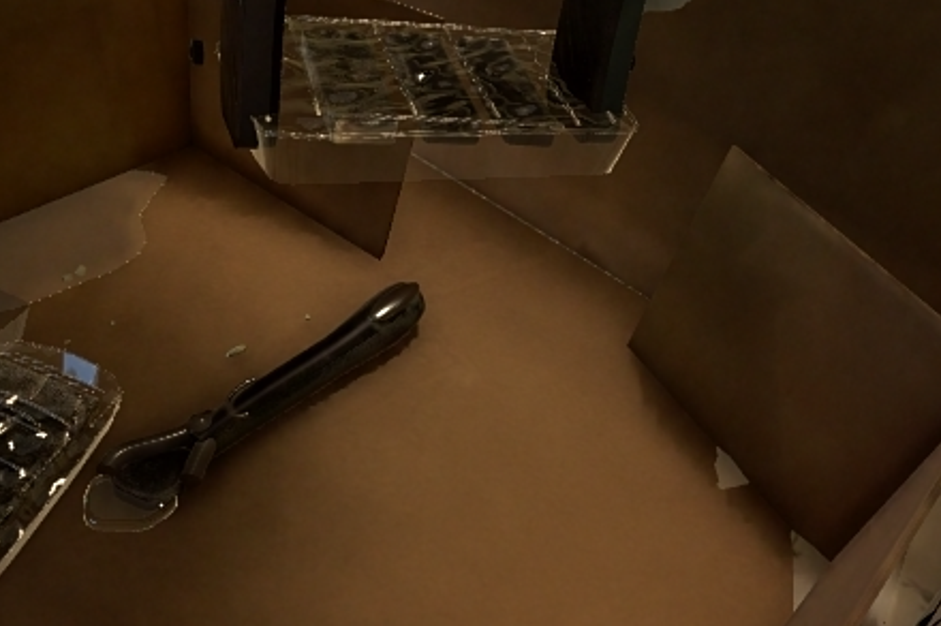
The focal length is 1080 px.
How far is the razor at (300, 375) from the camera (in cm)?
32.3
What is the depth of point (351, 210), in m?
0.391
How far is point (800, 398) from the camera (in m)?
0.316
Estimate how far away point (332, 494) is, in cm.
30.3
